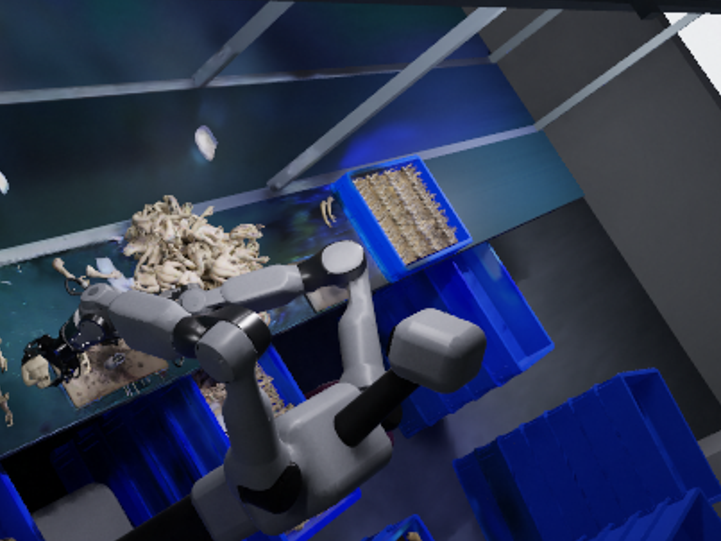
| range to the surface at [308, 174] | 351 cm. |
| Distance (the blue crate at pixel [364, 228], the surface at [124, 190]) | 97 cm. |
| d(the surface at [124, 335], the surface at [97, 264]) | 71 cm. |
| depth difference (the surface at [124, 190] farther than the surface at [124, 335]) | 89 cm. |
| camera range to the blue crate at pixel [364, 228] | 351 cm. |
| estimated depth of the surface at [70, 206] | 260 cm. |
| estimated depth of the surface at [97, 264] | 255 cm. |
| relative depth the surface at [349, 242] wrt the surface at [355, 430] | 33 cm. |
